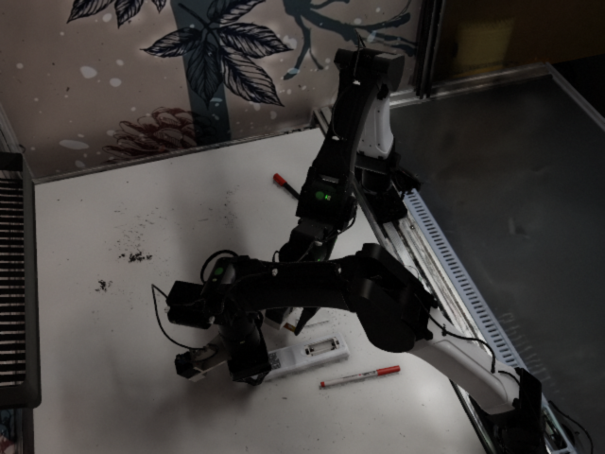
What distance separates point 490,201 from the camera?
1411 millimetres

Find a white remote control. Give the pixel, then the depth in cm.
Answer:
(316,346), 115.3 cm

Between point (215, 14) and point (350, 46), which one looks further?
point (215, 14)

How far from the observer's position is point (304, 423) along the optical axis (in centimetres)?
107.0

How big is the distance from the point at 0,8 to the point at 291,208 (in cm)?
68.5

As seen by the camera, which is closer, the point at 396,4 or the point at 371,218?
the point at 371,218

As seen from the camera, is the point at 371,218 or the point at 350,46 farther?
the point at 371,218

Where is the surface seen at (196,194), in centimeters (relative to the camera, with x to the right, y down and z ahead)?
(-23.7, -7.3, 142.8)

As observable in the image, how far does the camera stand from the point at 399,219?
1.368 meters

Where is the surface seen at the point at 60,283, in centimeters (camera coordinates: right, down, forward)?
(-47.6, 11.1, 126.5)

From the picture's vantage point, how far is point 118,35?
4.281ft

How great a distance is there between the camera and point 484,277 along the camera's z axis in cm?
127.3

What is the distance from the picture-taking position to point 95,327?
1196mm

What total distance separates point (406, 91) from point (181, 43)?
2.007ft

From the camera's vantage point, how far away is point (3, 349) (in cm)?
78.5

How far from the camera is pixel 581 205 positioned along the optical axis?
1.402 m

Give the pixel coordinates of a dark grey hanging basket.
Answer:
[8, 160]

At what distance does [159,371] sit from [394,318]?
509 mm

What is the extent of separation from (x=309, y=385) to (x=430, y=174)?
601mm
